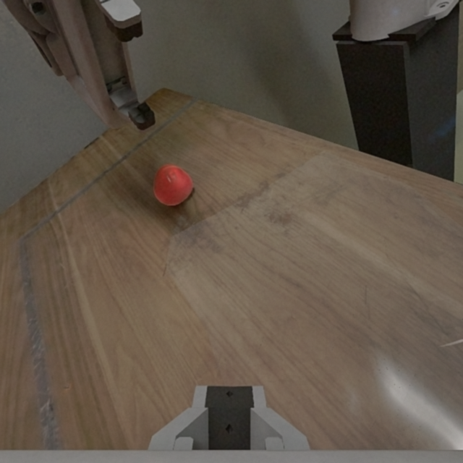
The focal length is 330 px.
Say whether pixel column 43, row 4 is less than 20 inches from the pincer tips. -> Yes
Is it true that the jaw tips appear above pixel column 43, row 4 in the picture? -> No
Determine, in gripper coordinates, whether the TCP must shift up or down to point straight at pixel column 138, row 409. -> down
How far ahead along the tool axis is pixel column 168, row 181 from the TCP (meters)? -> 0.340
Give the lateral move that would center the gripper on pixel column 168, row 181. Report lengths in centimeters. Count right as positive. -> -9.0
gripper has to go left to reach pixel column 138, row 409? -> Yes
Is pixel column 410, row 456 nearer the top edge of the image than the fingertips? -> No
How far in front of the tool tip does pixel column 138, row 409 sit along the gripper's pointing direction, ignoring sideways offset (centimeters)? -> 16.2
